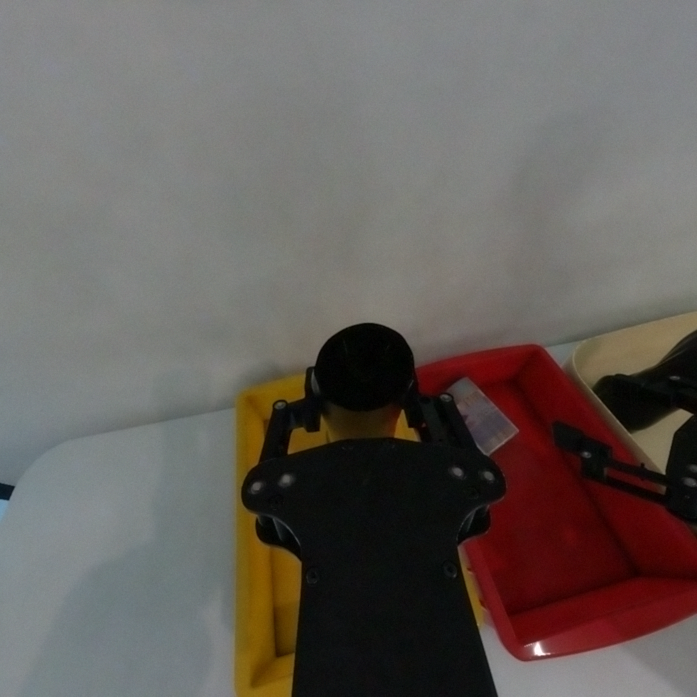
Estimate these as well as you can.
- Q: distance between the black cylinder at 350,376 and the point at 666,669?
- 386 millimeters.
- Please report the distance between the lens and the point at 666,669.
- 246 millimeters.
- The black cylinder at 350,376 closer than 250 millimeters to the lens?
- Yes.
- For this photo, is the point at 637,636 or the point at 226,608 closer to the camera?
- The point at 637,636.
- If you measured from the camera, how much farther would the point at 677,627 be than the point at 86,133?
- 106 millimeters.
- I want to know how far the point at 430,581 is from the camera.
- 77 millimeters.
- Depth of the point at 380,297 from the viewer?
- 293 millimeters.
